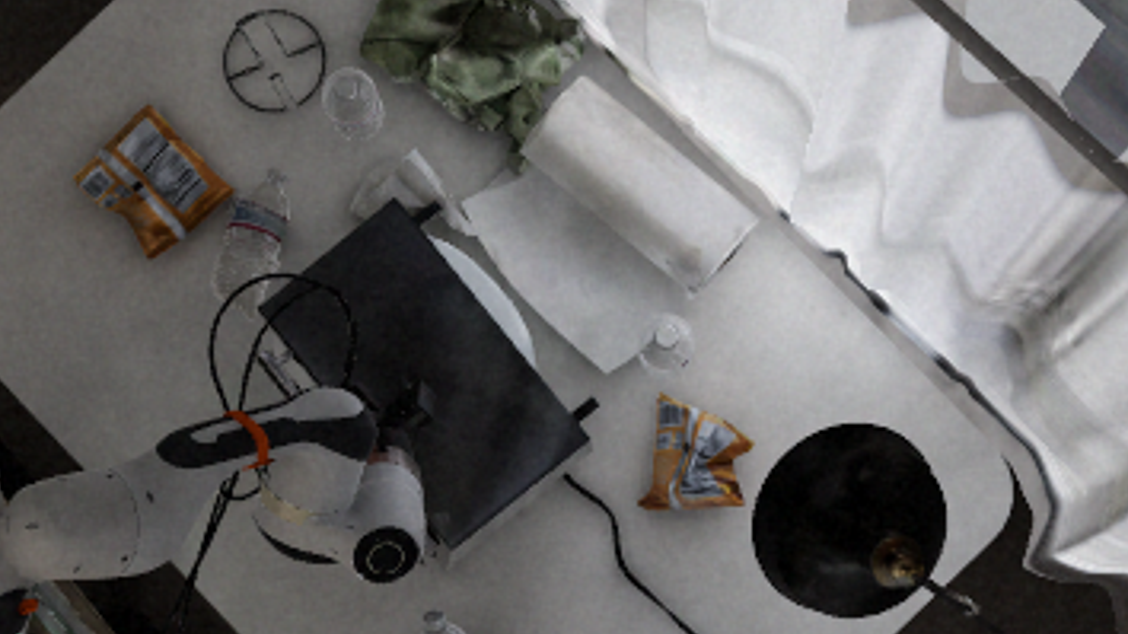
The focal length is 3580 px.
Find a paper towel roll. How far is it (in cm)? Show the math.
Location: (578, 230)
Opposite edges: (520, 150), (688, 301)
Size in the image = √((688 - 520)² + (301 - 150)²) = 226 px
True size ≈ 27.1 cm
Depth = focal length · true size / size in the image = 3580 · 27.1 / 226 = 429.3 cm
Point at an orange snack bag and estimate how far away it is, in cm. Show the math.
Location: (180, 199)
Opposite edges: (108, 140), (193, 225)
Size in the image = √((193 - 108)² + (225 - 140)²) = 120 px
True size ≈ 14.5 cm
Depth = focal length · true size / size in the image = 3580 · 14.5 / 120 = 432.6 cm
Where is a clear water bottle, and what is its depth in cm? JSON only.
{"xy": [358, 113], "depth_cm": 416.0}
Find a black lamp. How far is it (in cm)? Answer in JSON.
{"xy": [833, 527], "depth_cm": 360.5}
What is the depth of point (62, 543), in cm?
352.4
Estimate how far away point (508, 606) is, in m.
4.239
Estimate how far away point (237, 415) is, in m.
3.671
